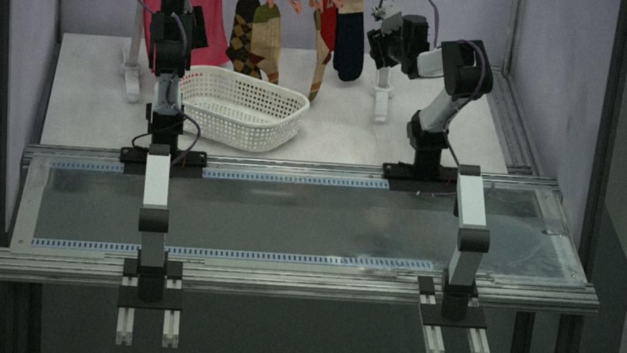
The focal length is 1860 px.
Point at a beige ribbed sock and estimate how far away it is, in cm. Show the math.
Location: (262, 38)
Edges: (251, 42), (280, 44)
Size in pixels = √((280 - 251)² + (44 - 42)²) = 29 px
Real size ≈ 7.5 cm
Depth = focal length · real size / size in pixels = 1860 · 7.5 / 29 = 481.0 cm
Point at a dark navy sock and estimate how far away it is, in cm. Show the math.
Location: (346, 15)
Edges: (338, 40), (364, 40)
Size in pixels = 364 - 338 = 26 px
Real size ≈ 6.8 cm
Depth = focal length · real size / size in pixels = 1860 · 6.8 / 26 = 486.5 cm
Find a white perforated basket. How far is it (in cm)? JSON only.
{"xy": [239, 133], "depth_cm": 436.0}
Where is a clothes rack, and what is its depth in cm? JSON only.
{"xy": [132, 86], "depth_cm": 463.4}
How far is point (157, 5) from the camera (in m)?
4.571
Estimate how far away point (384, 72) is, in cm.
473.5
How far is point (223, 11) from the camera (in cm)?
500.7
